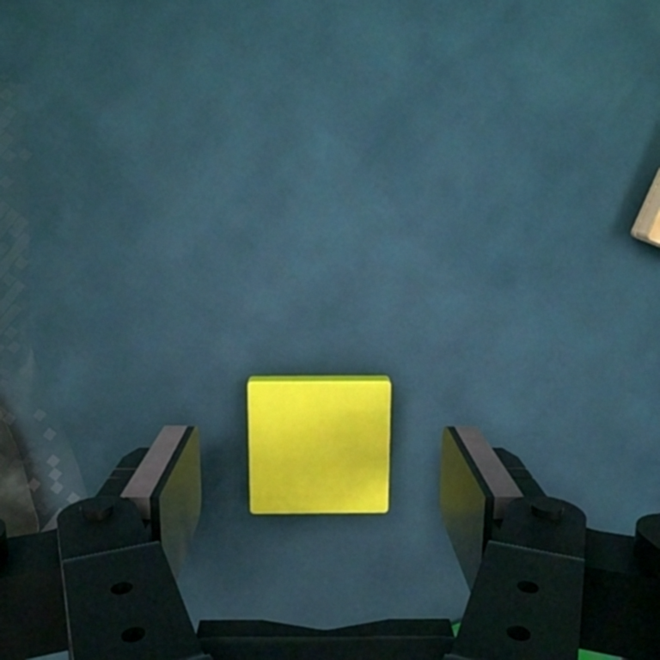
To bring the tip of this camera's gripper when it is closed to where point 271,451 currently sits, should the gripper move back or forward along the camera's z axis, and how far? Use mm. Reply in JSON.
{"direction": "forward", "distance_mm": 22}

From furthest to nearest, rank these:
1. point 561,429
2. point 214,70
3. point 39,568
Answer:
point 561,429, point 214,70, point 39,568

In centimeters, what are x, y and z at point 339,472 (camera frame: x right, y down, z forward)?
(0.2, 3.6, 17.6)

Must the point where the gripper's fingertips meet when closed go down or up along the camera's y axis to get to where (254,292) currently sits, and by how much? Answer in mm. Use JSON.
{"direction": "up", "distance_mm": 40}

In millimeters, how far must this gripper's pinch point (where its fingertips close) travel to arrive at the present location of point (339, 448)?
23

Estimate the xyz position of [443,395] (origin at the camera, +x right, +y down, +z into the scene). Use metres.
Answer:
(0.029, 0.017, 0.177)

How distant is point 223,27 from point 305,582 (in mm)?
141

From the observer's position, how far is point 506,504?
11.7 centimetres

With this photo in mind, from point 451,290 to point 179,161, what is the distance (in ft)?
0.238

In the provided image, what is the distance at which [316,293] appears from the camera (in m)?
0.171

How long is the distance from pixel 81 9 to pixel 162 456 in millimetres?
101

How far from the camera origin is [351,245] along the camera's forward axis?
0.168 m

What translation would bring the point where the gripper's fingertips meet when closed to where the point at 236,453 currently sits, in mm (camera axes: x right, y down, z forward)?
(-22, 1, 28)

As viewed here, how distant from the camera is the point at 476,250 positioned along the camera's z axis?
0.170 metres

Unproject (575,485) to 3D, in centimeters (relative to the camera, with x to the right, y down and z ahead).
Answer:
(6.5, 4.1, 18.4)

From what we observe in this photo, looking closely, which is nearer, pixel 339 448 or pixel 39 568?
pixel 39 568

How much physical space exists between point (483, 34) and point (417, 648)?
0.133 metres

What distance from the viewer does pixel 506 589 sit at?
8.1 cm

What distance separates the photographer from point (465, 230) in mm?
168

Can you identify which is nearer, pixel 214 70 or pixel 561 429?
pixel 214 70

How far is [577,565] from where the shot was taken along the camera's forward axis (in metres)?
0.086

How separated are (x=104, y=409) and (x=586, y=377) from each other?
12.3 cm

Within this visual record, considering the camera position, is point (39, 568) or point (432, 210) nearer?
point (39, 568)

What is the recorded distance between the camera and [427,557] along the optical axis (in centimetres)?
18.8

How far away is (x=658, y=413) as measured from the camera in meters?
0.180

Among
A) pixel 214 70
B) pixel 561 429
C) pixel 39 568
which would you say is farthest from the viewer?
pixel 561 429

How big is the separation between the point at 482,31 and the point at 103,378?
0.403 ft
